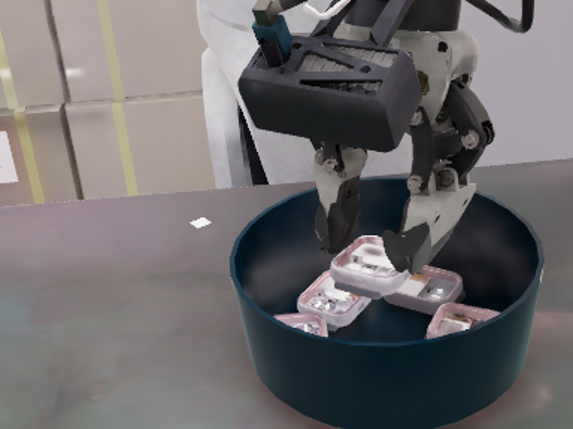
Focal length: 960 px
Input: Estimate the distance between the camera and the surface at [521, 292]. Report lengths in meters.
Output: Close to 0.572m.
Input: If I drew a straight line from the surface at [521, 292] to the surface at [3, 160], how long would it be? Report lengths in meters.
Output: ~1.229m
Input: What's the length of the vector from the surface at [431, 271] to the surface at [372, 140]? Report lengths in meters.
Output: That's roughly 0.267m.
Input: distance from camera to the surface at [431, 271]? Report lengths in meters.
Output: Approximately 0.629m.
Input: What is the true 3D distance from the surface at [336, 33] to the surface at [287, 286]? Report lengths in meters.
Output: 0.206m or so.
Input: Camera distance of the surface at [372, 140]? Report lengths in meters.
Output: Approximately 0.378m.
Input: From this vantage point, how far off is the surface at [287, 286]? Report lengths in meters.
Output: About 0.628m.
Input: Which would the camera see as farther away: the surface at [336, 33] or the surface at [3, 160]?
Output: It would be the surface at [3, 160].
